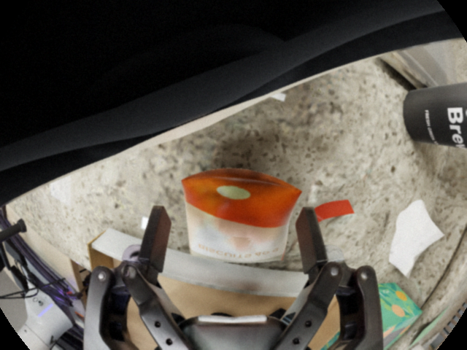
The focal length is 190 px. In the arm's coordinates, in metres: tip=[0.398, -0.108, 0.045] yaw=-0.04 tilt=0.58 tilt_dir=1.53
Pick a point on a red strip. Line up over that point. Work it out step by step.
Red strip: at (324, 214)
Spot straight below the gripper: (233, 189)
Gap right in the picture ≈ 0.089 m
Gap up in the picture ≈ -0.028 m
Picture right, in the arm's axes = (cos(yaw), sin(yaw)) = (cos(-0.04), sin(-0.04)) = (0.999, -0.040)
Picture up, in the arm's axes = (-sin(yaw), cos(yaw)) = (0.040, 0.999)
Move = gap right * picture right + gap up * picture up = 0.089 * (0.999, -0.040) + (-0.028) * (0.040, 0.999) = (0.088, -0.032) m
Goal = tip + move = (0.398, -0.108) + (0.088, -0.032) = (0.486, -0.140) m
Distance to move = sqrt(0.088^2 + (-0.032)^2) = 0.094 m
Lined up before moving (within 0.02 m)? 0.094 >= 0.02, so no
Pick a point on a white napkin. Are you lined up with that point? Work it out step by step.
White napkin: at (415, 216)
Spot straight below the gripper: (233, 189)
Gap right in the picture ≈ 0.268 m
Gap up in the picture ≈ -0.052 m
Picture right, in the arm's axes = (cos(yaw), sin(yaw)) = (cos(-0.04), sin(-0.04)) = (0.999, -0.040)
Picture up, in the arm's axes = (-sin(yaw), cos(yaw)) = (0.040, 0.999)
Move = gap right * picture right + gap up * picture up = 0.268 * (0.999, -0.040) + (-0.052) * (0.040, 0.999) = (0.266, -0.063) m
Goal = tip + move = (0.398, -0.108) + (0.266, -0.063) = (0.664, -0.171) m
Distance to move = sqrt(0.266^2 + (-0.063)^2) = 0.273 m
Lined up (within 0.02 m)? 0.273 >= 0.02, so no
